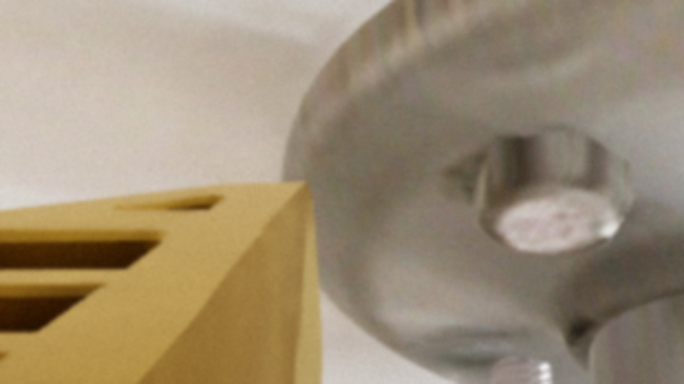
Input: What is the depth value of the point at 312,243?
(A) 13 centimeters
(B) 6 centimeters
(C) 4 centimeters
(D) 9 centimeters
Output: D
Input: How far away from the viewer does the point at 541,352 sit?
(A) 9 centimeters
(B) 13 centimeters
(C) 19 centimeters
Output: B
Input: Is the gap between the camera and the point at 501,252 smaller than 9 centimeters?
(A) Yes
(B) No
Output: B
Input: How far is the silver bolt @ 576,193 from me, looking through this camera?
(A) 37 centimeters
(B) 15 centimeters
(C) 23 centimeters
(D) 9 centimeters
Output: D
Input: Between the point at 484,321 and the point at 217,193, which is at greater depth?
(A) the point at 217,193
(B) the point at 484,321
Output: B
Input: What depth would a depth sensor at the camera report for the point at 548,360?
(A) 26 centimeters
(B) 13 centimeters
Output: B
